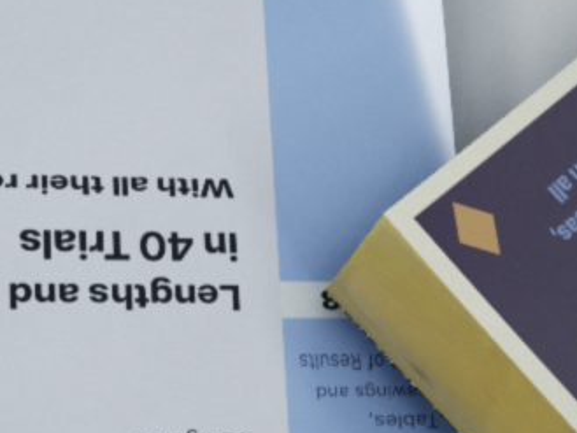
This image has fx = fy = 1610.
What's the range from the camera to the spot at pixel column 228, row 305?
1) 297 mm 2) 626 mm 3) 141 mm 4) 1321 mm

1) 297 mm

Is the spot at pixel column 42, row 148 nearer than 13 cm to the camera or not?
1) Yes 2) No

2) No

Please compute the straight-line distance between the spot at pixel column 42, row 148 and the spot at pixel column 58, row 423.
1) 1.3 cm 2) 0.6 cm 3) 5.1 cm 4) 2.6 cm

3) 5.1 cm

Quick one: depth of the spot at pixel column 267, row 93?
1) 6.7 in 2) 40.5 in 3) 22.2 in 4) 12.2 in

4) 12.2 in

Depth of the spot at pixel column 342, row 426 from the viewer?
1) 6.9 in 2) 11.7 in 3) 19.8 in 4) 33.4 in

2) 11.7 in

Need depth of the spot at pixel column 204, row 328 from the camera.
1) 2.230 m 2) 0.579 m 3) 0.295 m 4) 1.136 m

3) 0.295 m

